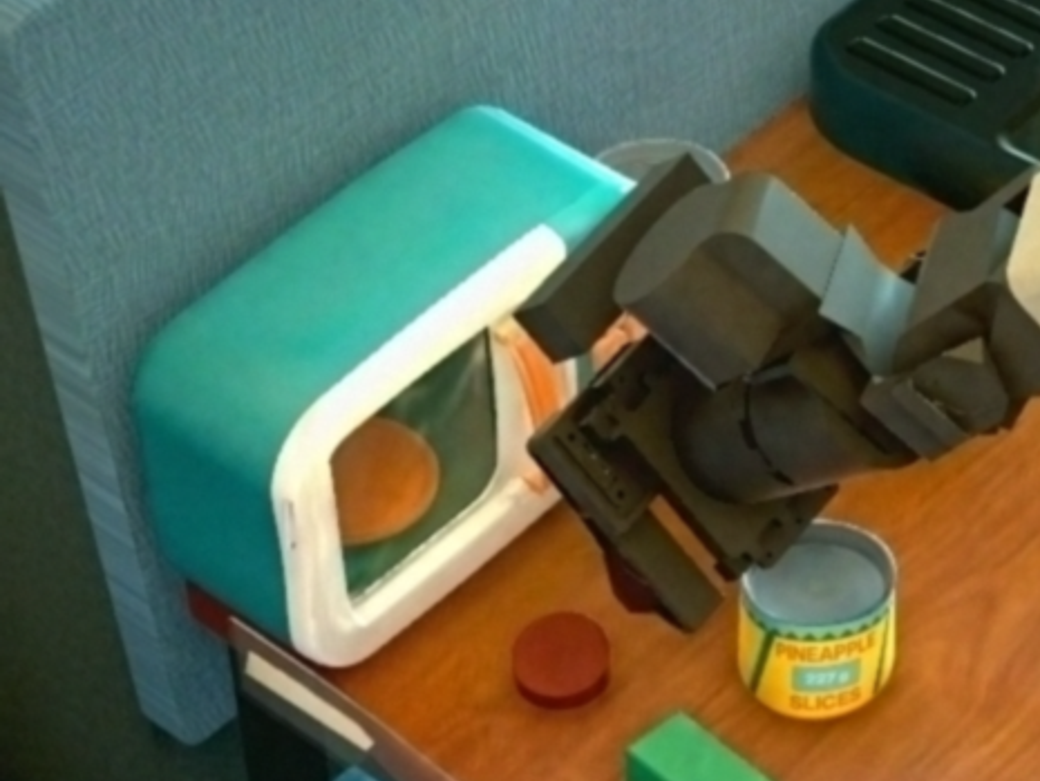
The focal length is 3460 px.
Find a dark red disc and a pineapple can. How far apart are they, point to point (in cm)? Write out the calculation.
Dark red disc: pixel (566, 659), depth ≈ 143.3 cm
Pineapple can: pixel (839, 632), depth ≈ 139.2 cm
Offset in the image plane ≈ 11.3 cm
Depth offset = 143.3 - 139.2 = 4.1 cm
Straight-line distance = √(offset in the image plane² + depth offset²) = √(11.3² + 4.1²) = 12.0 cm
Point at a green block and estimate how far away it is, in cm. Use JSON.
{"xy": [707, 770], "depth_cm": 136.8}
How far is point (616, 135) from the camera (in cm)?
161.4
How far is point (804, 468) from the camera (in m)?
1.270
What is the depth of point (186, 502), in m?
1.409
